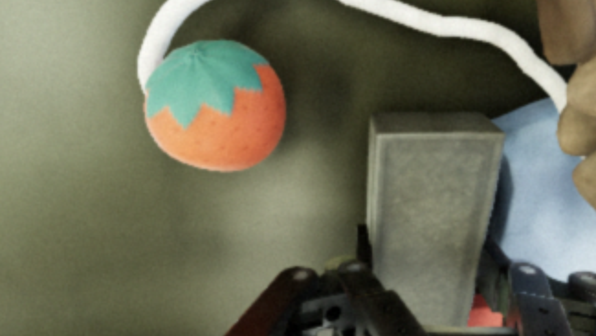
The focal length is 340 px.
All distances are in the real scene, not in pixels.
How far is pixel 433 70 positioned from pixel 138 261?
0.176 m

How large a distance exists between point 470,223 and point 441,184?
23mm

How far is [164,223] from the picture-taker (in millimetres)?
183

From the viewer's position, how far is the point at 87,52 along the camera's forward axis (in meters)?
0.149

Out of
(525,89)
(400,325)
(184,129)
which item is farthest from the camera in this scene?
(525,89)

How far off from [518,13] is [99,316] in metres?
0.263

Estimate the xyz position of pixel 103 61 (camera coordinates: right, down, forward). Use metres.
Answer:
(-0.075, -0.043, 0.150)

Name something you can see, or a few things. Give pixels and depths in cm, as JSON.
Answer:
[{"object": "red toy strawberry", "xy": [241, 112], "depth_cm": 10.9}, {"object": "white string", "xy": [417, 17], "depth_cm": 11.5}]

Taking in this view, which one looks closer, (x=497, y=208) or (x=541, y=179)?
(x=541, y=179)

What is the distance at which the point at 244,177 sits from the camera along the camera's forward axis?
166 millimetres

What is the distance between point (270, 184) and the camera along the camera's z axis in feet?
0.547

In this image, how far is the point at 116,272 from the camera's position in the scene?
0.658 feet

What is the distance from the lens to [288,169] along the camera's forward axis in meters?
0.162

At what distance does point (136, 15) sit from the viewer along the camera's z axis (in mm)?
140

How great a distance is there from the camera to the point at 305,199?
0.168m

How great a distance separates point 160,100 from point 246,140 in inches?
1.07

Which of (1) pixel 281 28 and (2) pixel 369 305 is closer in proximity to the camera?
(2) pixel 369 305

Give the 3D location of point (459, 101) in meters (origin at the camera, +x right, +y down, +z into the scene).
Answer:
(0.071, -0.029, 0.138)
